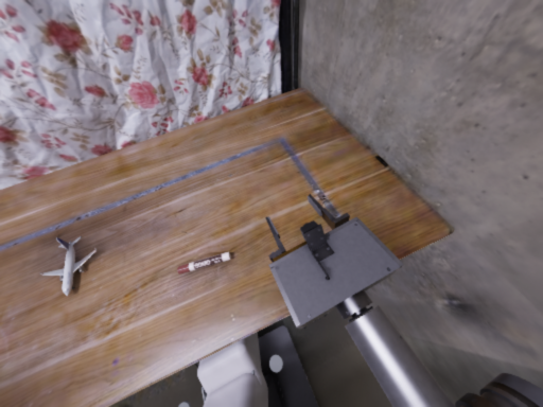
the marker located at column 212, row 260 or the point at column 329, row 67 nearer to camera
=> the marker located at column 212, row 260
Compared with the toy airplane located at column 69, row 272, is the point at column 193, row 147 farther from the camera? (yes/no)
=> yes
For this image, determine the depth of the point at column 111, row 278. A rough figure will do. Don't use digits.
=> seventeen inches
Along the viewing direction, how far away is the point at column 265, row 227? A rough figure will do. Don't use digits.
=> eighteen inches
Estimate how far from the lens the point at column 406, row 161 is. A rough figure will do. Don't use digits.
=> eighteen inches
